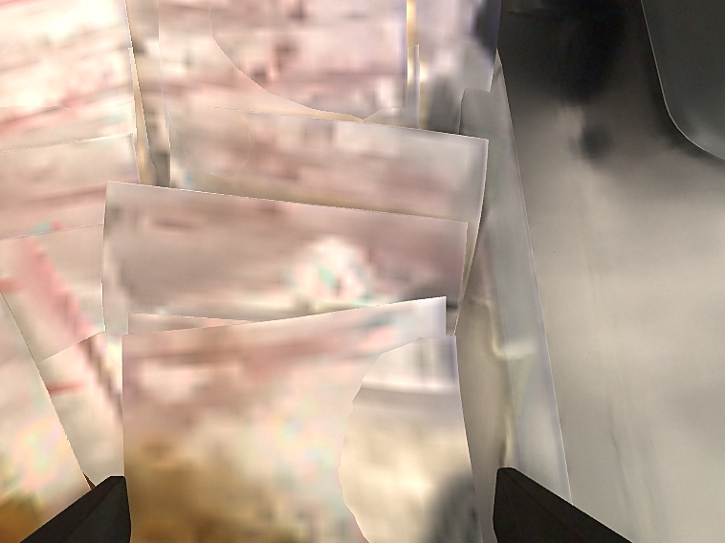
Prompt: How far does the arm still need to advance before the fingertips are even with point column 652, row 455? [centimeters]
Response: Approx. 6.2 cm.

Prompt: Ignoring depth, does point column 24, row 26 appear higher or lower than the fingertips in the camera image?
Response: Higher.

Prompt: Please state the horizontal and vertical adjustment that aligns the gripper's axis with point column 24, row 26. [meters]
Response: Left by 0.074 m and up by 0.095 m.

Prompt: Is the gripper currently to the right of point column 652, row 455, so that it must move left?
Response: Nope.

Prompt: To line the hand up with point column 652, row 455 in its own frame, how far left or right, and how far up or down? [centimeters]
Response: Right by 11.9 cm and down by 4.3 cm.

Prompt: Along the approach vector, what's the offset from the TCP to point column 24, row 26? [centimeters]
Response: Approx. 5.6 cm.

